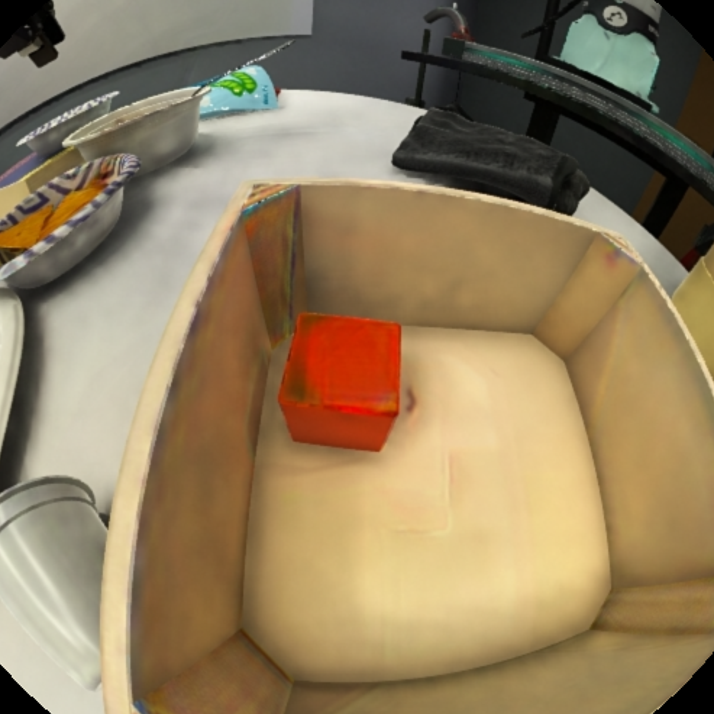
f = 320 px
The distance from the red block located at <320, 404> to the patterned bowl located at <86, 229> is 18 cm.
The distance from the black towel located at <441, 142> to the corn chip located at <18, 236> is 32 cm.
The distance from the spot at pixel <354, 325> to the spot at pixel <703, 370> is 10 cm.
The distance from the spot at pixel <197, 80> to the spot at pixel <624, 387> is 185 cm.
